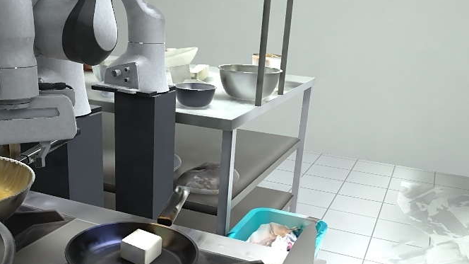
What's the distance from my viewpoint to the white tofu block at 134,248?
76.6 cm
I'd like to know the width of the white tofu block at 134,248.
6.0 cm
